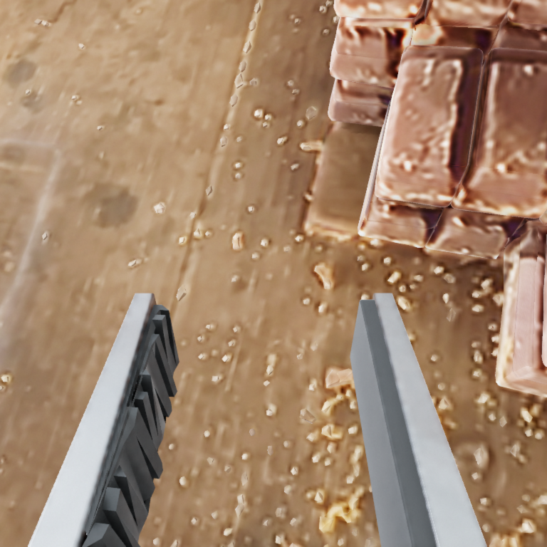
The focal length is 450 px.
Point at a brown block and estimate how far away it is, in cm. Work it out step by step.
Pixel: (417, 132)
Opposite edges: (417, 202), (440, 46)
Size in the image = sqrt((440 - 417)**2 + (202 - 46)**2) = 158 px
Actual size ~ 5.9 cm
Distance from the camera = focal length * actual size / size in the image = 450 * 5.9 / 158 = 16.8 cm
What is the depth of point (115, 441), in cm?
6.8
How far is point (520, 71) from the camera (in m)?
0.159
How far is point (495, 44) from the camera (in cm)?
17.0
